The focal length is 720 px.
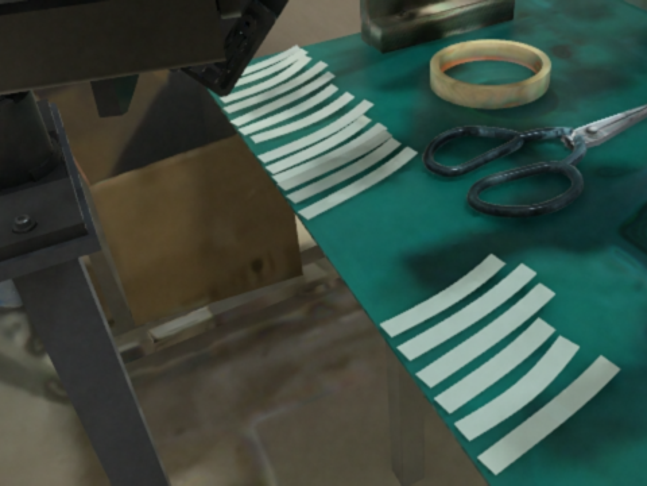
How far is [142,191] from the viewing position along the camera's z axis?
3.502 ft

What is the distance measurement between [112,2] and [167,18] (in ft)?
0.049

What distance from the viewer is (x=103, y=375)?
67.9 centimetres

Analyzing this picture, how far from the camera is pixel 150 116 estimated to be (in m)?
1.475

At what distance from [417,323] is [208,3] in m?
0.274

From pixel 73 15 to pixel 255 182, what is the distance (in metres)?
1.001

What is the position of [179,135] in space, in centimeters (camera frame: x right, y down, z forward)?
(-29.9, -22.4, 151.9)

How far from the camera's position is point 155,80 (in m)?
1.433

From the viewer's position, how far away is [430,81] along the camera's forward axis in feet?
2.069

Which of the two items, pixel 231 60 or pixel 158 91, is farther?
pixel 158 91

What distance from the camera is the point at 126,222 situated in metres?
1.092

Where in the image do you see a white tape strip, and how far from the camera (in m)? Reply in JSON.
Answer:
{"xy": [508, 407], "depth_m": 0.356}

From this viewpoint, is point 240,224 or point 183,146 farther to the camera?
point 183,146

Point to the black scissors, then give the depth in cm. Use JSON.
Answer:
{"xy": [582, 139], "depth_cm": 52.4}

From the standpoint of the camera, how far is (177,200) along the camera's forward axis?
1.106 m

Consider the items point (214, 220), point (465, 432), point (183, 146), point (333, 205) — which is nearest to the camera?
point (465, 432)

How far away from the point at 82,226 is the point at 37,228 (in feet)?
0.097

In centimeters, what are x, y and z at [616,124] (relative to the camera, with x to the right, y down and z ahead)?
(22.6, -9.1, 54.6)

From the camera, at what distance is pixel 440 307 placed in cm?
41.5

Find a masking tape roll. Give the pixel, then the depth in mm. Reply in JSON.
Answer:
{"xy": [440, 80], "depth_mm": 608}
